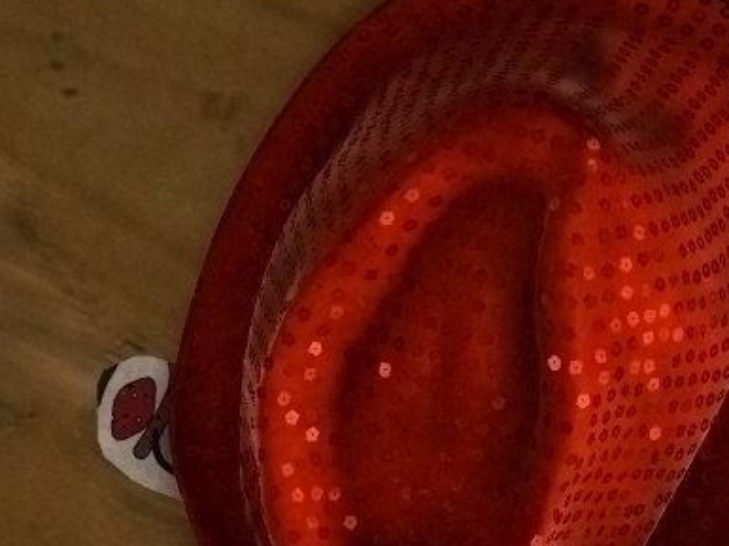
Q1. How far is the spot at [525, 193] from where the picture was taken (mm)? Reply in plain English.
A1. Maybe 901 mm.

Q2. How far is the red hat located at [439, 512] from where the picture was taken (mm)? Reply in plain English.
A2. Maybe 921 mm.

Q3. How far is the spot at [495, 197] from where the picture was taken (mm)? Reply in plain English.
A3. Maybe 905 mm.

Q4. How far is the spot at [337, 57] from where the picture was taken (mm)? Reply in plain English.
A4. Maybe 1010 mm.

Q5. How far is the spot at [420, 420] from where the picture was taken (mm)? Reply in plain English.
A5. Maybe 911 mm.

